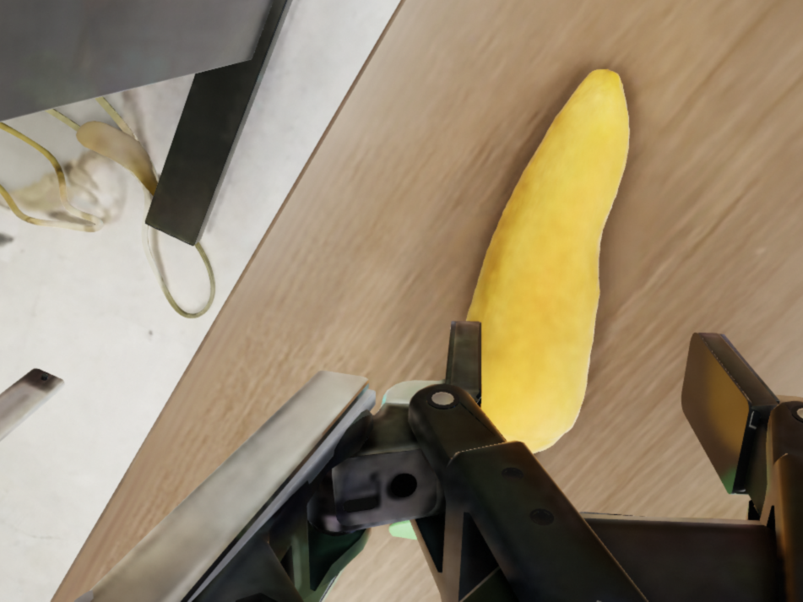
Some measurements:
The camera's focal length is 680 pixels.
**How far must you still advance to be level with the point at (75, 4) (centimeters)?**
29.0

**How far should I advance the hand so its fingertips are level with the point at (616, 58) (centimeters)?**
3.7

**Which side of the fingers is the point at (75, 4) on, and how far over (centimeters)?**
27.0 to the left

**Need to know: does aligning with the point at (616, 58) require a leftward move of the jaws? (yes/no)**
No.

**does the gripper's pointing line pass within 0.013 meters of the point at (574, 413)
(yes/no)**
No.

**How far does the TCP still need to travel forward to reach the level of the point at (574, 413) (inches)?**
0.6

